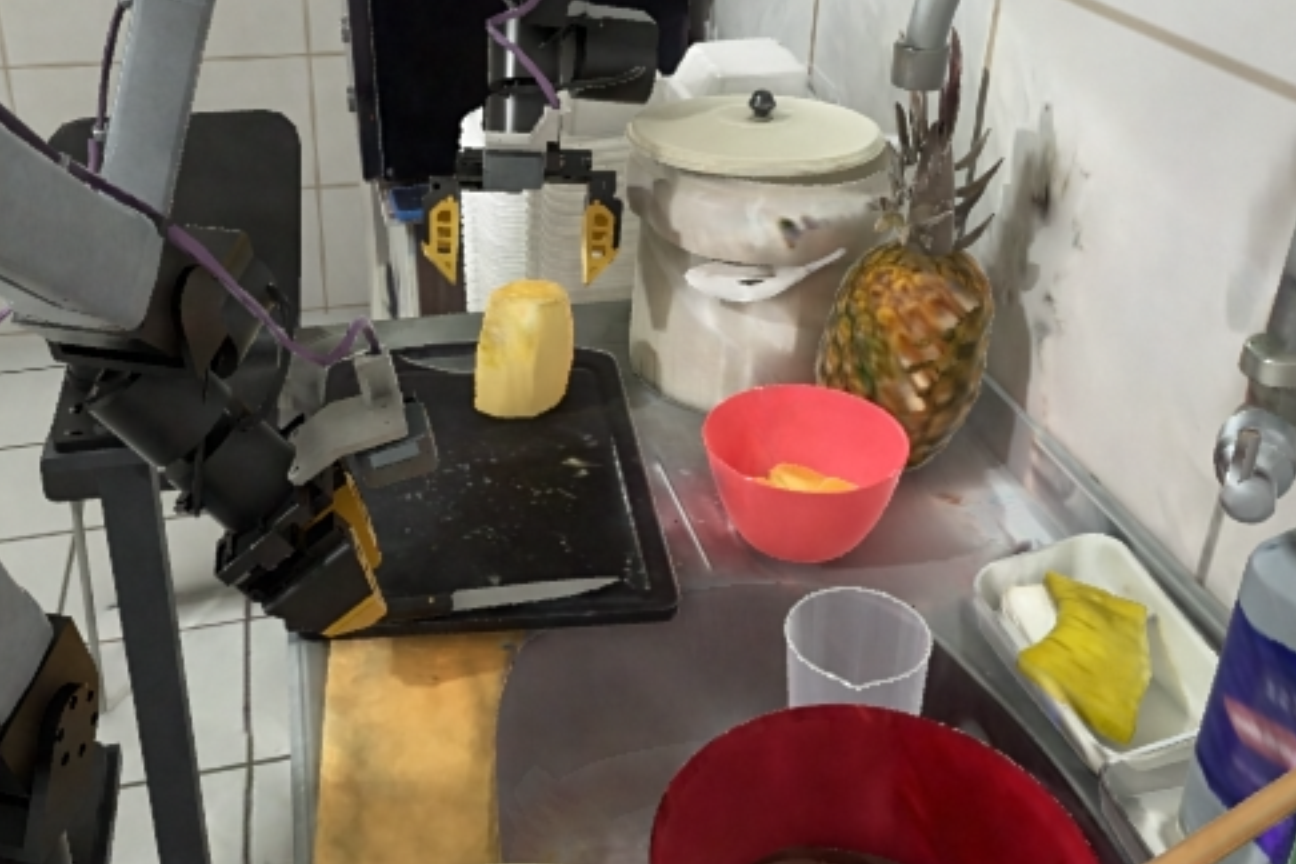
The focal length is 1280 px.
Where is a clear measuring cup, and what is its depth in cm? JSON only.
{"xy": [881, 633], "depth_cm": 79.5}
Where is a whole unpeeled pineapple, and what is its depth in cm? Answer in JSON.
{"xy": [921, 372], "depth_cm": 89.1}
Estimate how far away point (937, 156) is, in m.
0.853
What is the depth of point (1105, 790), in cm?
66.5
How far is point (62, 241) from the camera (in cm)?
53.5
